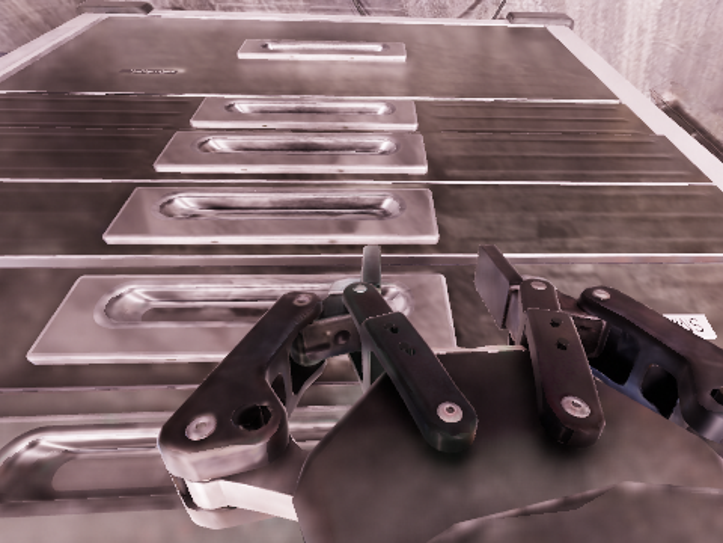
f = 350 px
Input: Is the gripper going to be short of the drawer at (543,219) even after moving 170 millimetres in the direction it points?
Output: No
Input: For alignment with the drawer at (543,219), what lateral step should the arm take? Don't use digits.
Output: Eighty-nine millimetres right
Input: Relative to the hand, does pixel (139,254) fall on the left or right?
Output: Left
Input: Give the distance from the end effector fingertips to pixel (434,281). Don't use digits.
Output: Thirty-one millimetres
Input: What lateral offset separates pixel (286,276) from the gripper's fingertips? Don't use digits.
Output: Seventy-three millimetres left
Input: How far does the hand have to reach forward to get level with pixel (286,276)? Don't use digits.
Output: Twenty-seven millimetres
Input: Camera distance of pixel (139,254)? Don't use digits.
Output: Two hundred six millimetres
